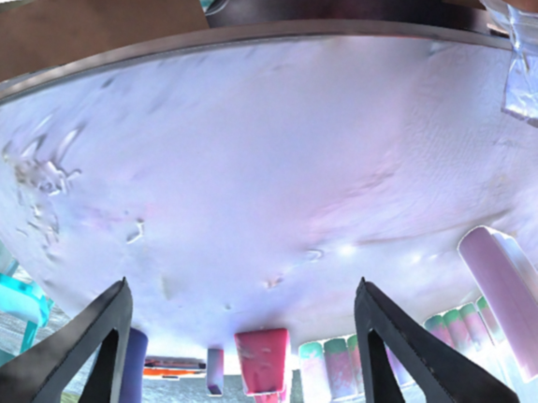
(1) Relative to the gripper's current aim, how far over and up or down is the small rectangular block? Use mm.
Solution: Left 40 mm, then down 347 mm.
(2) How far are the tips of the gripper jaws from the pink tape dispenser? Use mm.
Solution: 304 mm.
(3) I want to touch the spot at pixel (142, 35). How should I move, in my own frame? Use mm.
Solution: Left 111 mm, then up 87 mm, then forward 267 mm.
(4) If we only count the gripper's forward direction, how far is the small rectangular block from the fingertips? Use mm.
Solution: 129 mm.
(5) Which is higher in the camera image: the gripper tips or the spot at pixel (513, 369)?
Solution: The gripper tips.
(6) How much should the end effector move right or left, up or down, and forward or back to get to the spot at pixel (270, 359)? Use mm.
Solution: Right 41 mm, then down 282 mm, then forward 105 mm.
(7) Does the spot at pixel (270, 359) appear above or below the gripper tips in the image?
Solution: Below.
